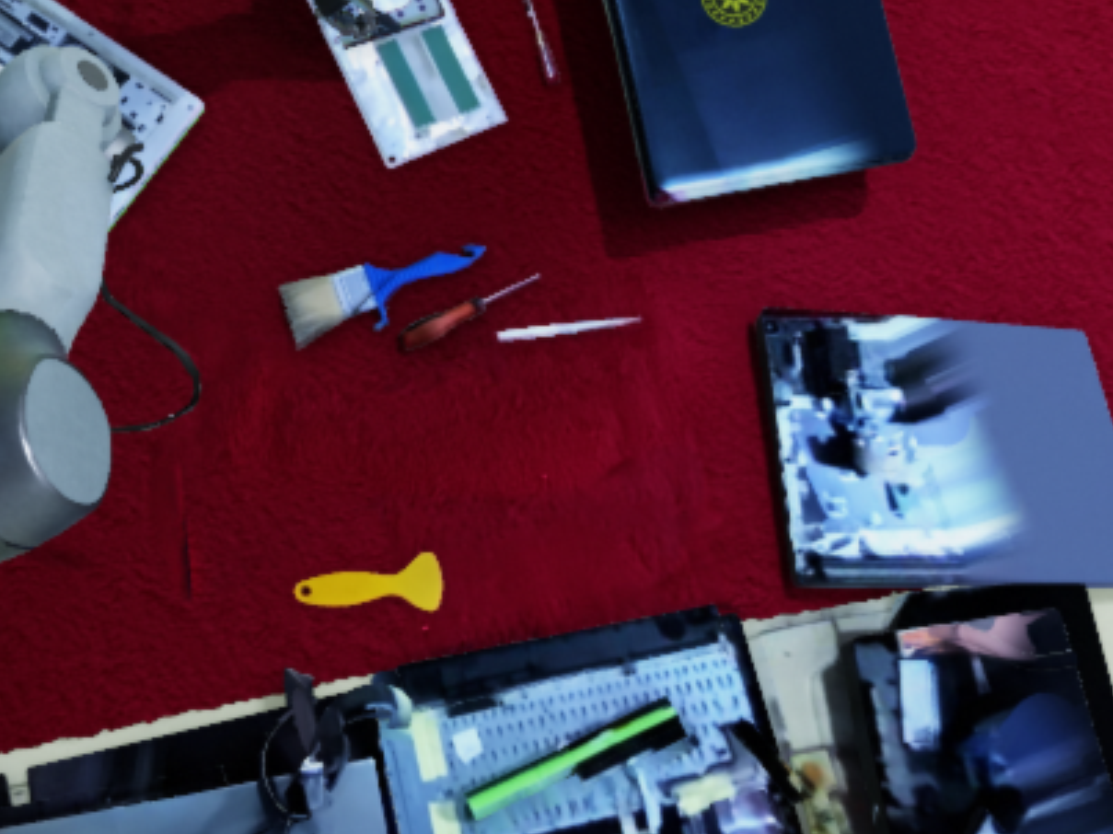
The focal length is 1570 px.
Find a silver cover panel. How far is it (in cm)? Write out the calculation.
Location: (437, 98)
Edges: (353, 98), (468, 43)
Span in the image = √((468 − 353)² + (98 − 43)²) = 127 px
Physical span ≈ 12.2 cm
Distance from the camera = focal length × physical span ÷ span in the image = 1570 × 12.2 ÷ 127 = 150.8 cm
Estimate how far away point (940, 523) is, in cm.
137.5
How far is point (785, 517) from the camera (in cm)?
139.2
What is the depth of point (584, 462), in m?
1.41
